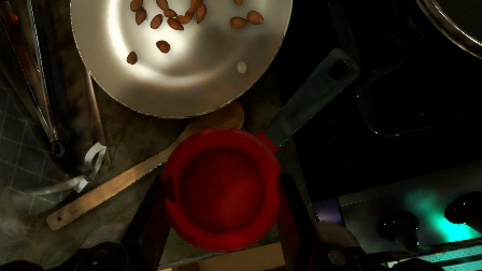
**Question:** What's the z-distance of the stove knob at column 480, row 203 from the camera?
[A] 11.2 centimeters
[B] 22.3 centimeters
[C] 5.7 centimeters
**Answer:** B

**Question:** Compute the displacement from the fingertips to the beige plate at column 170, row 80 in the end-effector frame.
[A] right: 7.1 centimeters, up: 1.5 centimeters, forward: 18.7 centimeters
[B] left: 7.1 centimeters, up: 1.5 centimeters, forward: 18.7 centimeters
**Answer:** B

**Question:** What advance is still needed to bring the fingertips level with the grate at column 442, row 115?
[A] 5.9 centimeters
[B] 10.0 centimeters
[C] 28.5 centimeters
[D] 16.9 centimeters
**Answer:** B

**Question:** vertical gripper-frame offset to the grate at column 442, row 115, in cm?
**Answer:** Up: 0.1 centimeters

